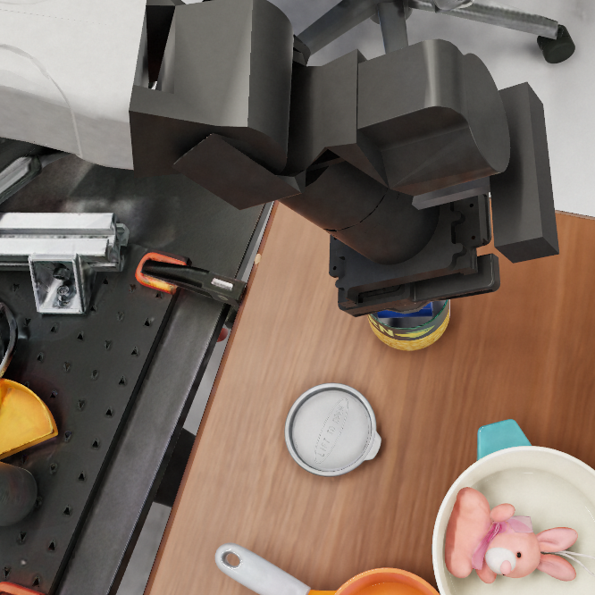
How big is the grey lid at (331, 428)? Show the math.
True size ~ 6.6 cm
Opposite edges: (288, 450), (372, 409)
Size in the image = sqrt((372 - 288)**2 + (450 - 409)**2) = 93 px
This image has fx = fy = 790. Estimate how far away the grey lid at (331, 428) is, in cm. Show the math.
Depth = focal length * true size / size in the image = 790 * 6.6 / 93 = 56.1 cm
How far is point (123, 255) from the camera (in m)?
0.689
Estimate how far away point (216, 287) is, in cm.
63.6
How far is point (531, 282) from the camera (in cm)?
62.0
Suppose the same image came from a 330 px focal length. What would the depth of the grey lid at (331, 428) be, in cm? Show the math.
Depth = focal length * true size / size in the image = 330 * 6.6 / 93 = 23.4 cm
